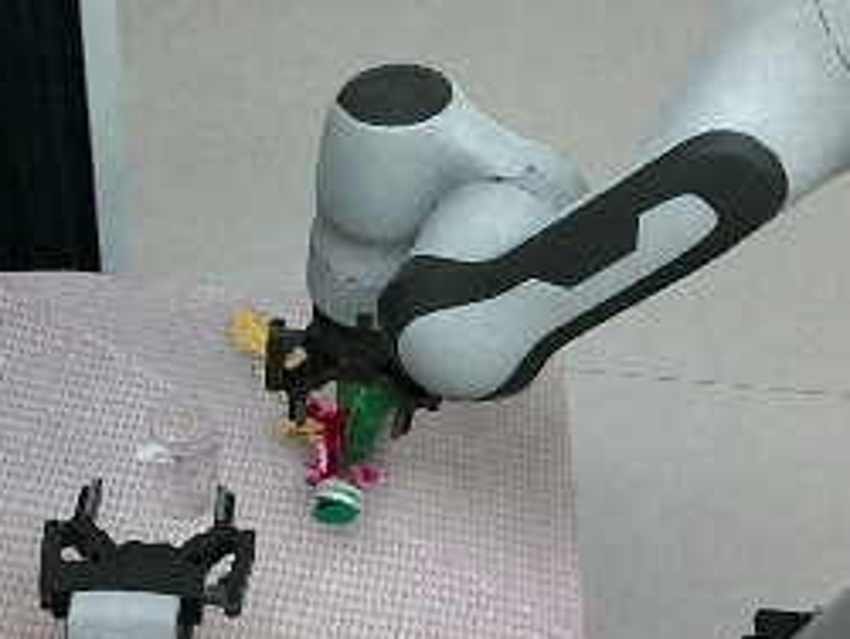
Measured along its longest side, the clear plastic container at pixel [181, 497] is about 11.4 cm.
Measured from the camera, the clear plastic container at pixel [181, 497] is 101.6 cm away.
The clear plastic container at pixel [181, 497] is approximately 5.8 cm in width.
